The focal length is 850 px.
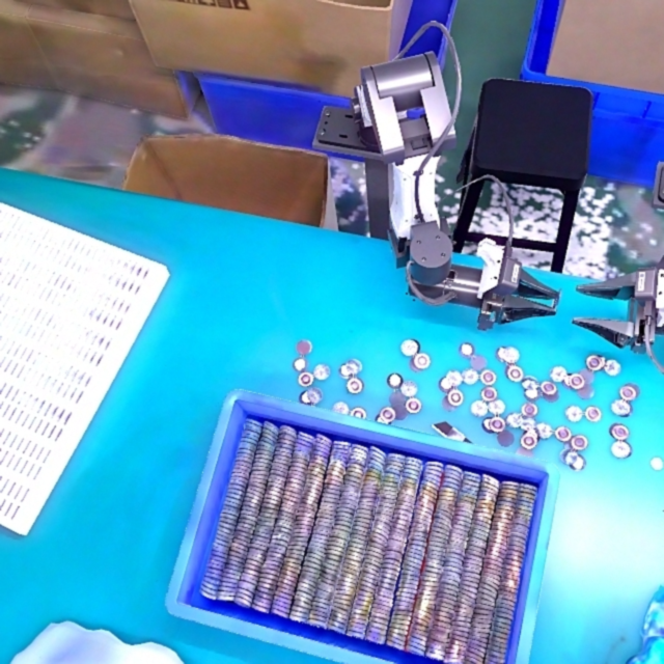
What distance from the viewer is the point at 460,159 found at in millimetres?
2356

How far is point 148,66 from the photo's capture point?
2.292 metres

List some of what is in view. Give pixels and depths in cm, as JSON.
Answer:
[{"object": "stool", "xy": [543, 133], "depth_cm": 183.7}]

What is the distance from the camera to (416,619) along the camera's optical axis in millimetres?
1097

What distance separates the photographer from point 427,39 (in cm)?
242.4

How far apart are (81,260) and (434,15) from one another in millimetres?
1423

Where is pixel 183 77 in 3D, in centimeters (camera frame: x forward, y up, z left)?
(234.8, 70.7, 41.3)

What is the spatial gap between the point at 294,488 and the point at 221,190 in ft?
3.346

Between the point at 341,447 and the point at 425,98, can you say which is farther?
the point at 341,447

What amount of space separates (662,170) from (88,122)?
1711mm

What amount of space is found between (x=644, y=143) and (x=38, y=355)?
157.0 cm

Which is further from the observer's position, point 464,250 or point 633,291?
point 464,250

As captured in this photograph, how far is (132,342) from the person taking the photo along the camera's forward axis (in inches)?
52.03

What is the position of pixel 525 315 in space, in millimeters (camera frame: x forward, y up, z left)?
(1195, 23, -273)

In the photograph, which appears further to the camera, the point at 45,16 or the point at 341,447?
the point at 45,16

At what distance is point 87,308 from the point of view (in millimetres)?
1319

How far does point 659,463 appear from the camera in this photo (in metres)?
1.195

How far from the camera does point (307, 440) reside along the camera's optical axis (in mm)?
1194
